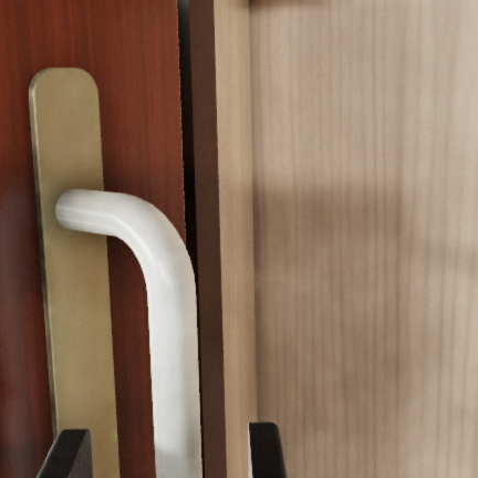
> How big is the gap between the gripper tips and the spot at column 12, row 259?
Measured from the fingertips, the spot at column 12, row 259 is 2.2in away.
> Tell me whether the spot at column 24, row 353 is left or right of the end effector.
Measured against the claw, the spot at column 24, row 353 lies left.
> What is the remaining forward travel for the fingers to reach the spot at column 24, row 353?
The forward offset of the spot at column 24, row 353 from the gripper's fingertips along the gripper's axis is 0.5in.
